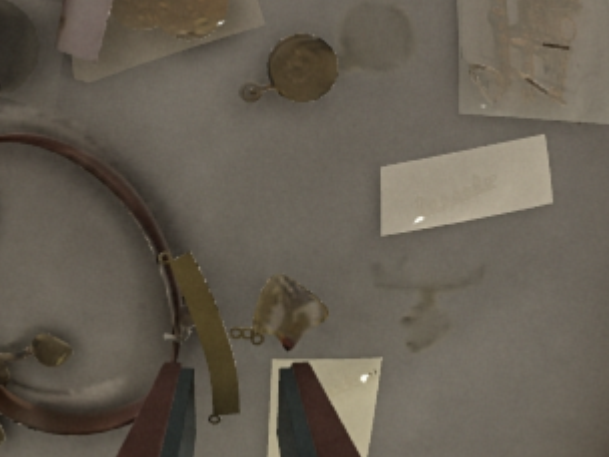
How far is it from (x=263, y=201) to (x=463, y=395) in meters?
0.115

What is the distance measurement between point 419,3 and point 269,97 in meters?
0.057

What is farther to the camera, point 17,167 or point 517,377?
point 517,377

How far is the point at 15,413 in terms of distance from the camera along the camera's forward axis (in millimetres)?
149

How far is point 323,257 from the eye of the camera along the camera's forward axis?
154mm

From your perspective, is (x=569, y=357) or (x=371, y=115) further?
(x=569, y=357)

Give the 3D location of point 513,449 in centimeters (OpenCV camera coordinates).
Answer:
(10.1, 10.5, 19.3)

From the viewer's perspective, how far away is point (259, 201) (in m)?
0.146

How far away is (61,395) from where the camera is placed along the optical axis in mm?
161

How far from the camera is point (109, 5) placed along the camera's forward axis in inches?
4.56

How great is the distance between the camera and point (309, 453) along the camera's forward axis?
0.074m

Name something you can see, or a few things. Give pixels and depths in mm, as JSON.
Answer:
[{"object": "gold bar pendant", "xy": [191, 275], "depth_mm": 101}]

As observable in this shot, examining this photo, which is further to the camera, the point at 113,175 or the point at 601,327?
the point at 601,327

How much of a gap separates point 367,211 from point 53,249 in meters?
0.106

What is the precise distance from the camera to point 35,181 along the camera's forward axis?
13.6 cm

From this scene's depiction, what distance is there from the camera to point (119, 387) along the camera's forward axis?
0.161m

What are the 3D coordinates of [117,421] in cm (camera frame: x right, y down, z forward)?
(-6.5, 7.2, 15.2)

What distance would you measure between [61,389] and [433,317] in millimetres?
144
